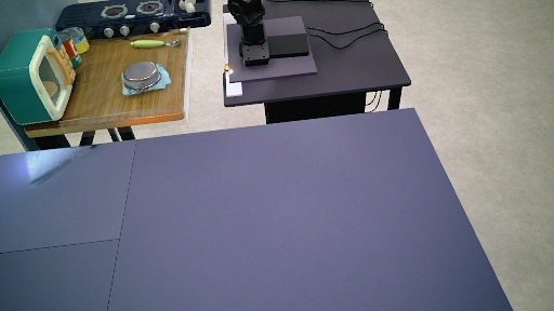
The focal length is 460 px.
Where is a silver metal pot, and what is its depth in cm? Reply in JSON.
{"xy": [141, 78], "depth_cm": 116.8}
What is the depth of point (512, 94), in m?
2.126
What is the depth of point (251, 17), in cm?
122.3
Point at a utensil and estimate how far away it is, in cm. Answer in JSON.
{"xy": [140, 43], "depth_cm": 133.3}
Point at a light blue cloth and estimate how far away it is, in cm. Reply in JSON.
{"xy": [163, 83], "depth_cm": 119.8}
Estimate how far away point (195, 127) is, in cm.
211.0
